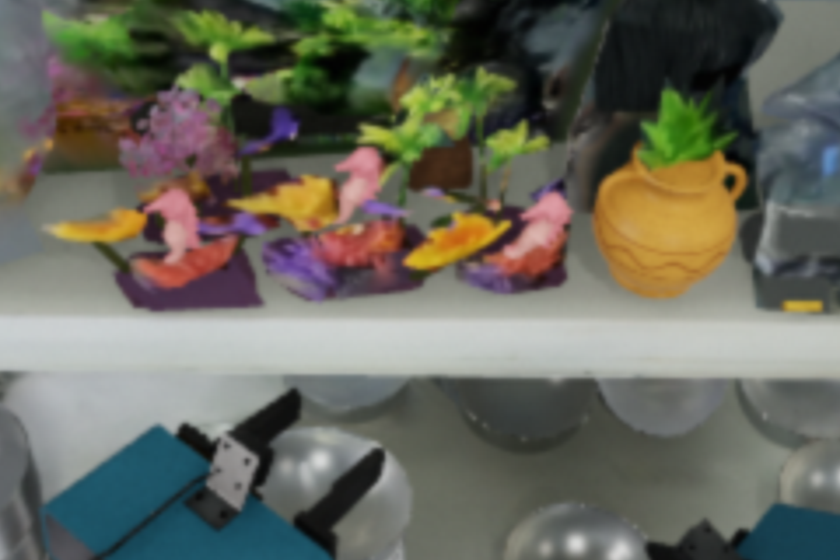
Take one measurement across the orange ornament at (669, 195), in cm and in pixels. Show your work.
Physical size ≈ 10.4 cm
Endpoints: (649, 297), (689, 96)
Size in the image = sqrt((689 - 649)^2 + (297 - 96)^2) = 205 px
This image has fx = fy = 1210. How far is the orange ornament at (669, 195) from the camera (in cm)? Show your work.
Distance from the camera = focal length * physical size / size in the image = 1210 * 10.4 / 205 = 61.4 cm
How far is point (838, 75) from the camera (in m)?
0.629
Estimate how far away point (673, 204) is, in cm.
59.3
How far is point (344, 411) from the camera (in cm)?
97.1
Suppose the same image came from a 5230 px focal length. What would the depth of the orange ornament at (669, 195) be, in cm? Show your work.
Distance from the camera = focal length * physical size / size in the image = 5230 * 10.4 / 205 = 265.3 cm
